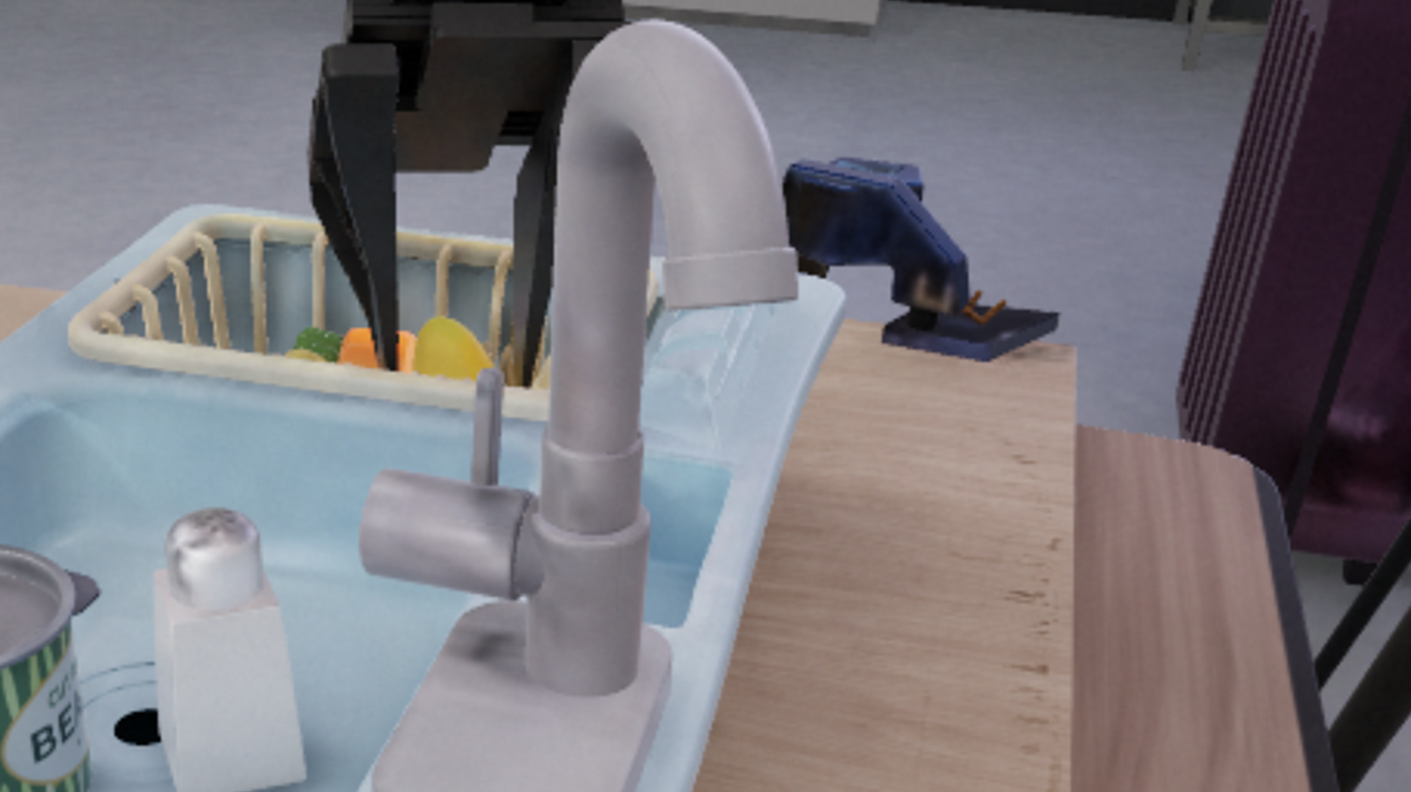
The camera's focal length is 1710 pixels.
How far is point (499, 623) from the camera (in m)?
0.416
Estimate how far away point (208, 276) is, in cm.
65.5
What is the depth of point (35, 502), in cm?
55.9
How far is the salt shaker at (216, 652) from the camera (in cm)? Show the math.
Physical size ~ 7.8 cm
Opposite edges: (193, 510), (240, 791)
Apparent size = sqrt((240 - 193)**2 + (791 - 510)**2) = 285 px
Distance = focal length * physical size / apparent size = 1710 * 7.8 / 285 = 46.8 cm
